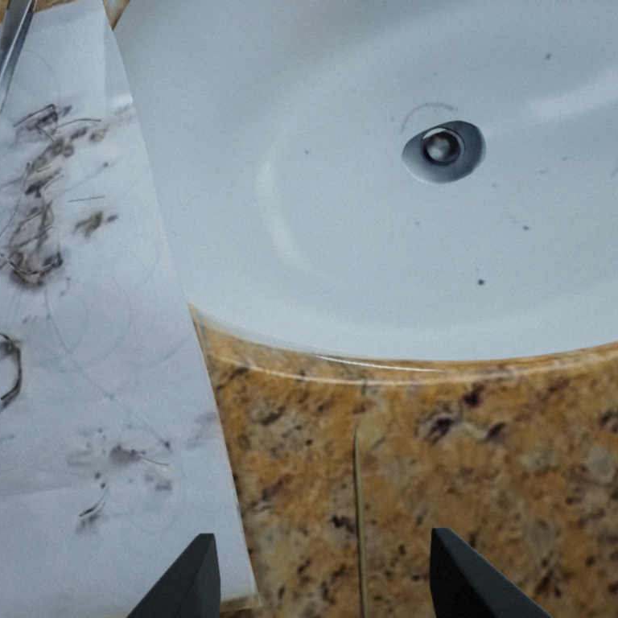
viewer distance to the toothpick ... 16.1 cm
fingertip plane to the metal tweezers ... 14.1 cm
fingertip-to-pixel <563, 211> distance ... 29.4 cm
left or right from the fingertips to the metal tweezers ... left
